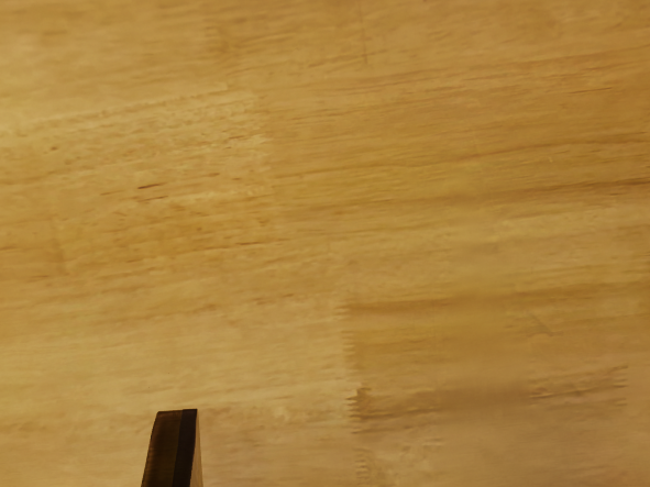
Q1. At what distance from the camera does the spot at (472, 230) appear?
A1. about 42.0 cm

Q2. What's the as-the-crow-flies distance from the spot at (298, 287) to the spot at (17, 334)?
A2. about 14.6 cm

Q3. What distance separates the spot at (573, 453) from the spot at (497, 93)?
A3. about 18.3 cm

